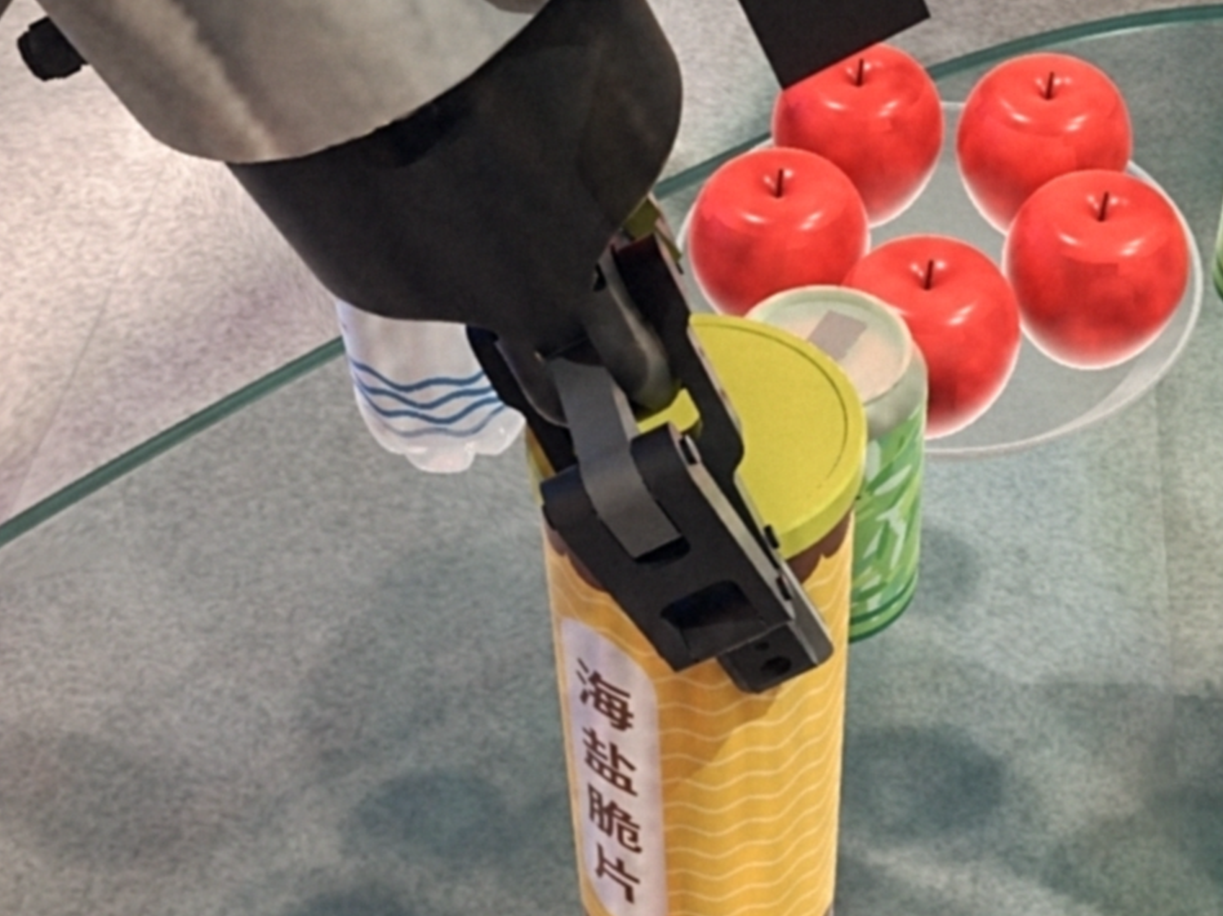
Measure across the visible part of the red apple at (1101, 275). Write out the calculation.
True size ~ 7.2 cm
Edge pixels: (1068, 175), (1129, 358)
Apparent size = sqrt((1129 - 1068)**2 + (358 - 175)**2) = 193 px
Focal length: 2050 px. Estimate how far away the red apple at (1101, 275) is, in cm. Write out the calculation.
Depth = focal length * true size / apparent size = 2050 * 7.2 / 193 = 76.5 cm
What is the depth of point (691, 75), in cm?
157.0
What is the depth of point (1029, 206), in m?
0.755
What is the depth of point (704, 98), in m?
1.550
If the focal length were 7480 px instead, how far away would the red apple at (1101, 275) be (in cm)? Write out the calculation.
Depth = focal length * true size / apparent size = 7480 * 7.2 / 193 = 279.0 cm
